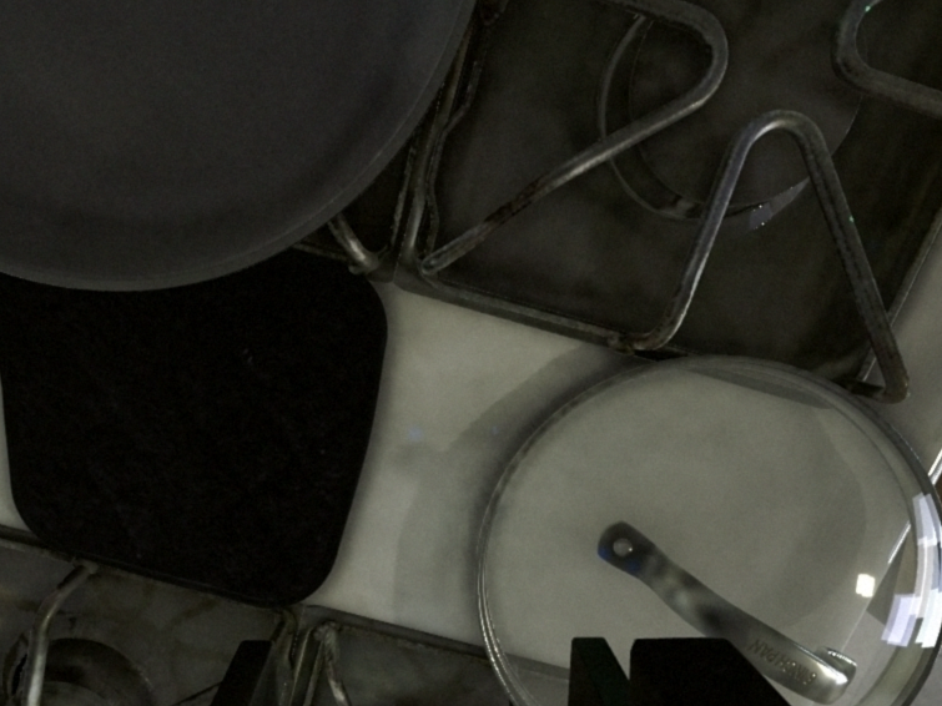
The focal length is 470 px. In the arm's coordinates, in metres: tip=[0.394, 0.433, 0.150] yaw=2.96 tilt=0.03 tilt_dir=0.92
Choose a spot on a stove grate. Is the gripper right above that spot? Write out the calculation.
Stove grate: pixel (640, 4)
Going straight down, the gripper lands at: (434, 466)
Error right in the picture ~ 0.066 m
Error up in the picture ~ 0.177 m
Picture right, in the arm's axes = (cos(yaw), sin(yaw)) = (cos(2.96), sin(2.96)) = (-0.984, 0.181)
Picture up, in the arm's axes = (-sin(yaw), cos(yaw)) = (-0.181, -0.984)
Move = error right * picture right + error up * picture up = 0.066 * (-0.984, 0.181) + 0.177 * (-0.181, -0.984) = (-0.097, -0.162) m
Goal = tip + move = (0.394, 0.433) + (-0.097, -0.162) = (0.297, 0.271) m
Length of the move = sqrt((-0.097)**2 + (-0.162)**2) = 0.189 m
Lined up (within 0.02 m)? 0.189 >= 0.02, so no
